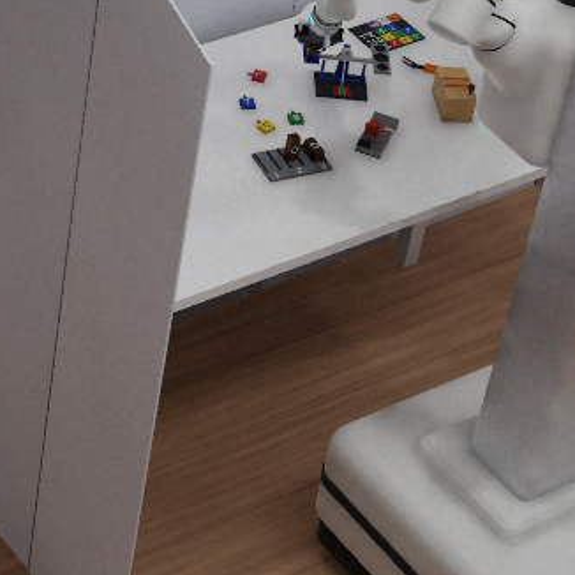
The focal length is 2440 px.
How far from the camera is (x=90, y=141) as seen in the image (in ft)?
12.429

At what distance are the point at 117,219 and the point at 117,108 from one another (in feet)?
0.598

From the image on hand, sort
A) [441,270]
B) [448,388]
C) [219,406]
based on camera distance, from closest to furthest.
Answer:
[448,388], [219,406], [441,270]

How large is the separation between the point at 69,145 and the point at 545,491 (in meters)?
1.091

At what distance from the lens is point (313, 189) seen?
4255 mm

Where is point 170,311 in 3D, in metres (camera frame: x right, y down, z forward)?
(-0.172, 0.035, 3.580)

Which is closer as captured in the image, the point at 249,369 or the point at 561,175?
the point at 561,175

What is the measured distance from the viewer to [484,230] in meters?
5.440

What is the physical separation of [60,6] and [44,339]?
656 millimetres

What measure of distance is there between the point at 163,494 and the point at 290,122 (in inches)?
31.17

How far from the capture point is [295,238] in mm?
4145

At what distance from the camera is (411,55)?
4.608m

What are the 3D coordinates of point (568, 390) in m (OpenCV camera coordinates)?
(0.476, 0.175, 4.142)

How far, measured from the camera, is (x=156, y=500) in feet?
15.299

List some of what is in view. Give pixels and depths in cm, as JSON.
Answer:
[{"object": "case", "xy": [459, 92], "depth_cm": 444.6}, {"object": "balance", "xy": [323, 85], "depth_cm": 447.8}, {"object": "tray", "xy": [300, 168], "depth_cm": 428.4}, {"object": "chart", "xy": [397, 29], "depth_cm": 466.0}]

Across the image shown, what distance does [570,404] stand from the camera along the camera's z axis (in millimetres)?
4177

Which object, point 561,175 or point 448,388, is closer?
point 561,175

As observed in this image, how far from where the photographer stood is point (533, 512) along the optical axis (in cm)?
428.8
